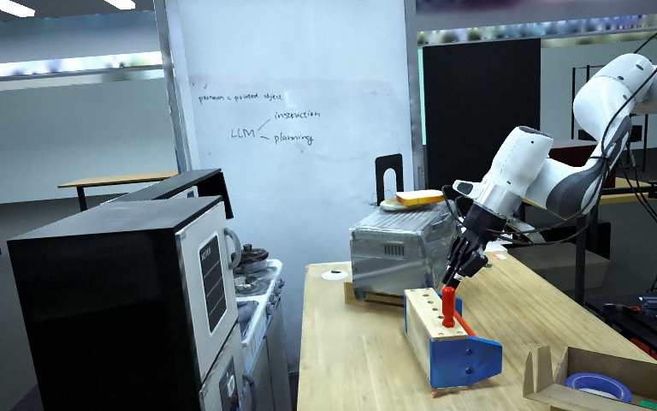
How distant is the black bookend at (x=391, y=163) from the point at (x=347, y=199)?
2.2 feet
Tell me which of the blue masking tape at (x=574, y=382) and the black bookend at (x=391, y=163) is more distant from the lens.
the black bookend
Of the toy bread slice at (x=406, y=200) and the red toy screwdriver at (x=446, y=295), which is a longer way from the camera?
the toy bread slice
